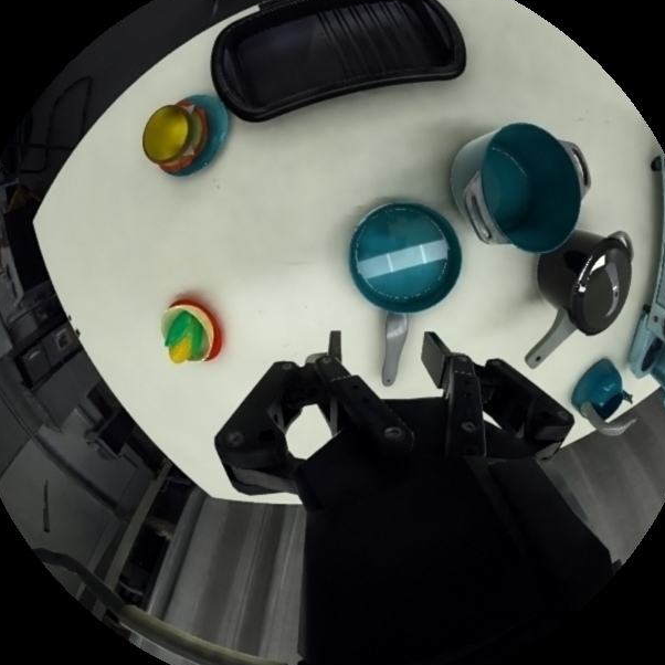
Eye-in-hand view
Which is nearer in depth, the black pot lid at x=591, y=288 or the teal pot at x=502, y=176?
The black pot lid.
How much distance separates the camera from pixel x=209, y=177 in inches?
9.1 inches.
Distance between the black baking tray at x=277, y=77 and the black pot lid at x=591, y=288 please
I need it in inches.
15.1 inches.
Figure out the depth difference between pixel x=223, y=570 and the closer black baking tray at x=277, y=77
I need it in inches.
17.5 inches.
